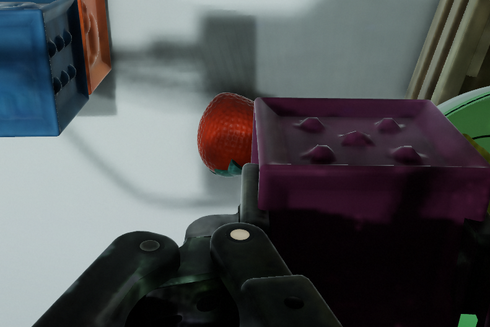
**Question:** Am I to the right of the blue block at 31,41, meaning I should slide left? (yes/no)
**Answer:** Yes

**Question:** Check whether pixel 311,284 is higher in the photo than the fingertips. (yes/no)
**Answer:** No

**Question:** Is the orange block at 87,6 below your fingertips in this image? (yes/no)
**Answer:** No

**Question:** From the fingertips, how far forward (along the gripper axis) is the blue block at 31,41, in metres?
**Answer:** 0.089

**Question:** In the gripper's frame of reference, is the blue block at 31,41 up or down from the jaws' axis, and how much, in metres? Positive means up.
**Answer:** 0.023

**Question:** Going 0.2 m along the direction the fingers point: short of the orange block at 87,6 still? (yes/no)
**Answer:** No

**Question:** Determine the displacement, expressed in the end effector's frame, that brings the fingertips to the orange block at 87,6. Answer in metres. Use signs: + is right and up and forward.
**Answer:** -0.114, 0.025, 0.165

